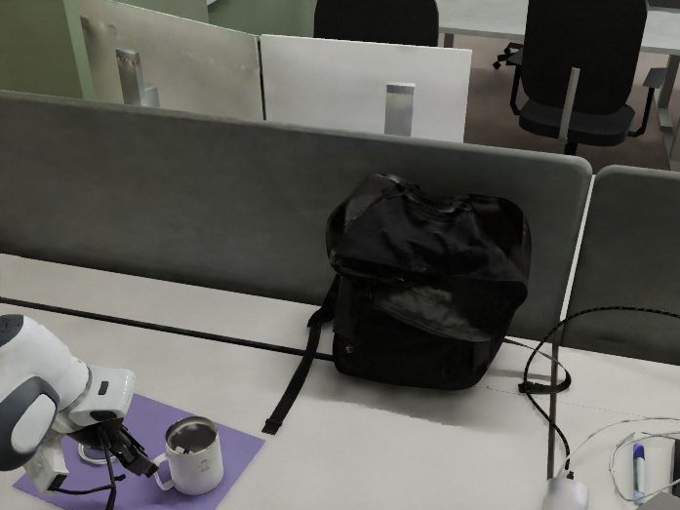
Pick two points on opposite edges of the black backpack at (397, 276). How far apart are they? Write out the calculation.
True size ≈ 40.7 cm
Edges: (382, 173), (413, 387)
Apparent size = sqrt((413 - 382)^2 + (387 - 173)^2) = 216 px
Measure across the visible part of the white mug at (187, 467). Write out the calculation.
True size ≈ 12.5 cm
Edges: (182, 418), (191, 495)
Apparent size = sqrt((191 - 182)^2 + (495 - 418)^2) = 78 px
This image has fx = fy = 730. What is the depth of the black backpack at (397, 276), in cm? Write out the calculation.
Depth = focal length * true size / apparent size = 730 * 40.7 / 216 = 137.6 cm
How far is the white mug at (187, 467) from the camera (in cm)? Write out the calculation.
Depth = focal length * true size / apparent size = 730 * 12.5 / 78 = 117.0 cm
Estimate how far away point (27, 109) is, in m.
1.55
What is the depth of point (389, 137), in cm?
141.5
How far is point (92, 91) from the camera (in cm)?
248.0
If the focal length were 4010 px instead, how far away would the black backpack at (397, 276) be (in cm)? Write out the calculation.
Depth = focal length * true size / apparent size = 4010 * 40.7 / 216 = 755.6 cm
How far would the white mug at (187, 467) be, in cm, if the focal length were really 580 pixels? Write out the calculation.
Depth = focal length * true size / apparent size = 580 * 12.5 / 78 = 92.9 cm
